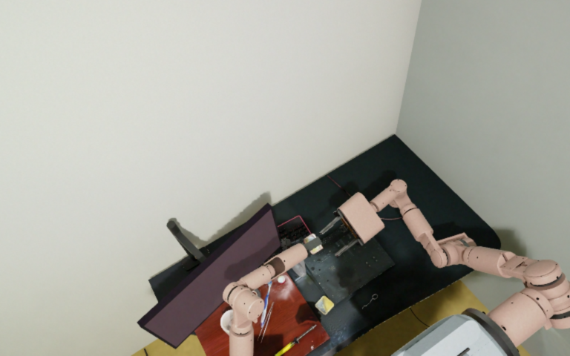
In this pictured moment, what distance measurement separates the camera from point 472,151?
5.550ft

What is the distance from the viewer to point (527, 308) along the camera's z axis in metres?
1.01

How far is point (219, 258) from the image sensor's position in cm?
135.2

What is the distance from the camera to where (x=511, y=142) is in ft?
4.86

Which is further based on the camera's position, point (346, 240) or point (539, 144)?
point (346, 240)

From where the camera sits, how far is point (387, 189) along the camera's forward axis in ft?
4.87

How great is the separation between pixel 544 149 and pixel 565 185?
0.14 m

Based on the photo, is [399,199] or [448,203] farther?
[448,203]

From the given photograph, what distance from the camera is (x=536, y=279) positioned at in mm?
1034

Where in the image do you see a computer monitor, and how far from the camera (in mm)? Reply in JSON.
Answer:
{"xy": [200, 304], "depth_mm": 1443}

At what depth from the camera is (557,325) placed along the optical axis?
1.05 meters

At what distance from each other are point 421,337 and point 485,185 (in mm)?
994

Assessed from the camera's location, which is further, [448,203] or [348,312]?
[448,203]

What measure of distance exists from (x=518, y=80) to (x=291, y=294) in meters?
1.09

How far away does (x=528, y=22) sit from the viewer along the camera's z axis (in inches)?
46.76

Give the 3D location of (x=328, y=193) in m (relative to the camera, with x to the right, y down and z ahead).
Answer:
(0.195, 0.068, 1.904)

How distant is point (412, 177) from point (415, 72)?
464 millimetres

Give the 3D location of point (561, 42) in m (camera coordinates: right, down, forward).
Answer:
(0.740, -0.363, 1.136)
